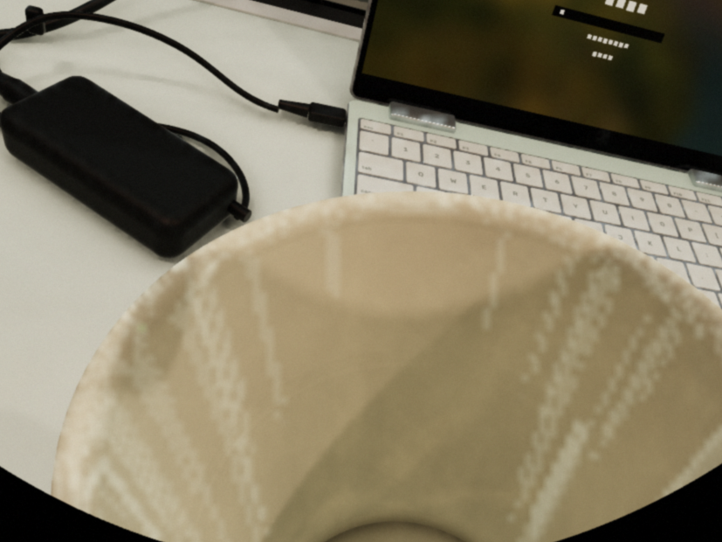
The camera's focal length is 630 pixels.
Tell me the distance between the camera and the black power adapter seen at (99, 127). 29.9 centimeters
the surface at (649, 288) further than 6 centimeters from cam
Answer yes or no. yes
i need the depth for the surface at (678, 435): 8.2 centimeters
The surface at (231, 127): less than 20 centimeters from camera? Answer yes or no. no
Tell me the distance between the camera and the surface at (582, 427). 10.0 centimeters
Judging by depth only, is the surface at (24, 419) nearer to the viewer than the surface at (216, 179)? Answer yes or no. yes
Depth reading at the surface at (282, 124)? 37.3 centimeters
